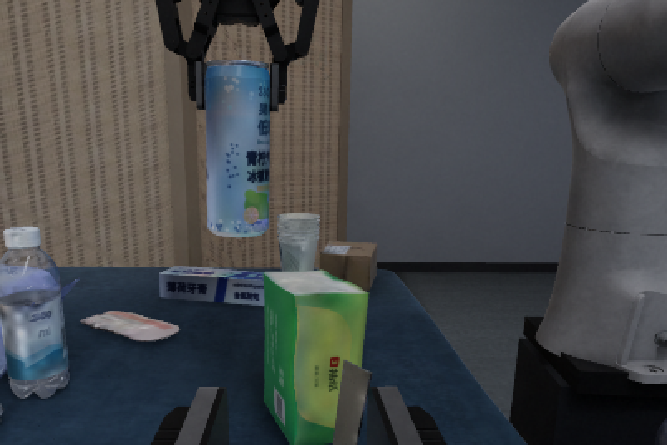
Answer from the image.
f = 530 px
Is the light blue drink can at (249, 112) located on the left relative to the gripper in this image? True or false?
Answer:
True
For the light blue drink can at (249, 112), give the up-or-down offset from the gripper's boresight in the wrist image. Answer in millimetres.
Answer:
About 92 mm up.
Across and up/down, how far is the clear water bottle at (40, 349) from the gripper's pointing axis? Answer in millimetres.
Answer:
You'd move 241 mm left and 123 mm down.
